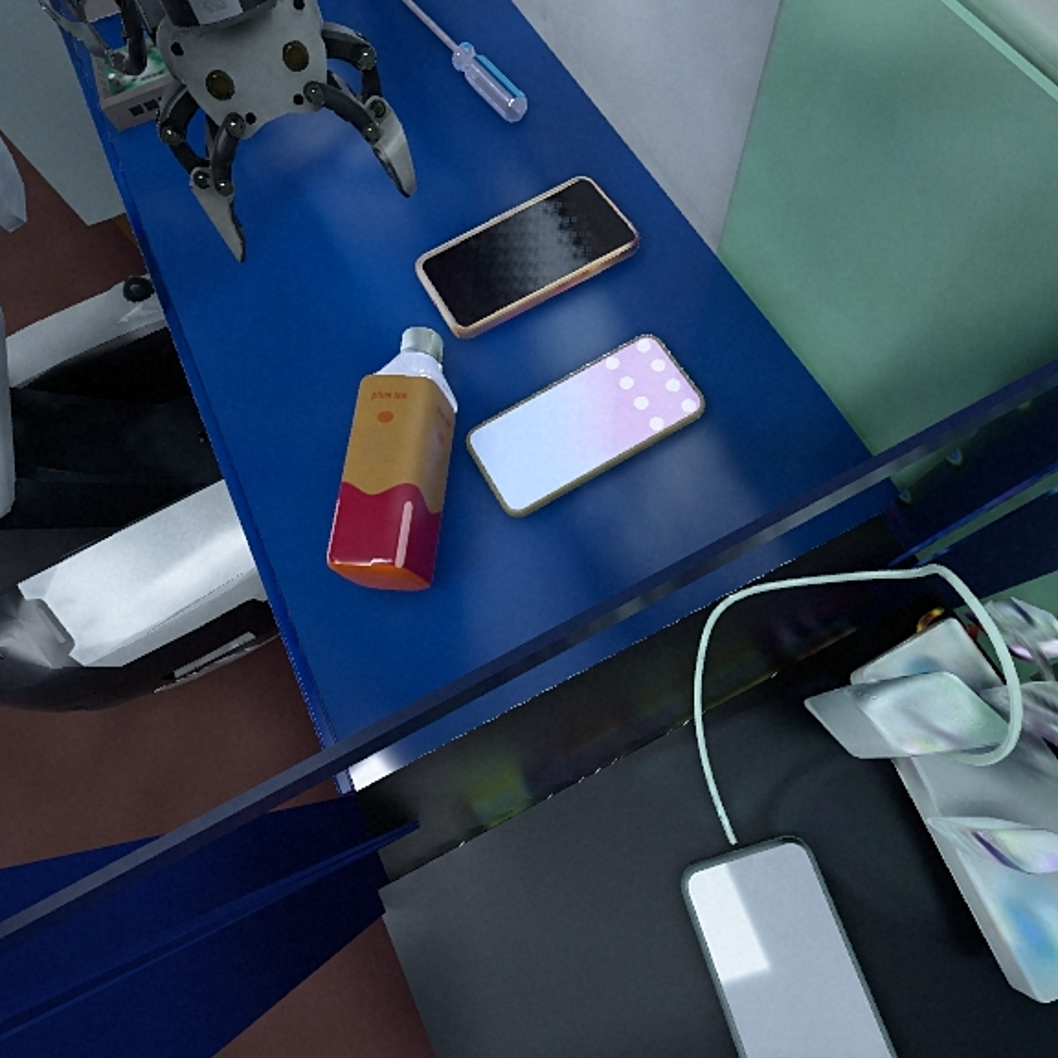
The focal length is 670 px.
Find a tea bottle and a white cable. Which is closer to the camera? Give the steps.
Tea bottle: pixel (388, 480), depth ≈ 41.7 cm
White cable: pixel (1016, 697), depth ≈ 25.0 cm
Depths: 25.0 < 41.7
Closer to the camera: white cable
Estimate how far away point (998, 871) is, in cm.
34.4
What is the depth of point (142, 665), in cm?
95.5
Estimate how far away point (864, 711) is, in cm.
30.8
